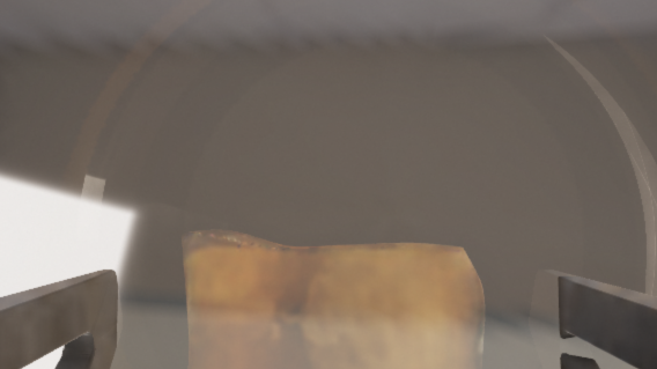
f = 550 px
From where the picture was taken, pixel (73, 288) is about 3.8 inches away.
The camera is separated from pixel (91, 319) by 4.1 inches.
The distance of pixel (590, 318) from pixel (38, 331) is about 3.5 inches.
The distance separating pixel (634, 361) and pixel (53, 316) is roughly 3.6 inches.
The estimated depth of pixel (53, 316) from the camera is 3.5 inches.
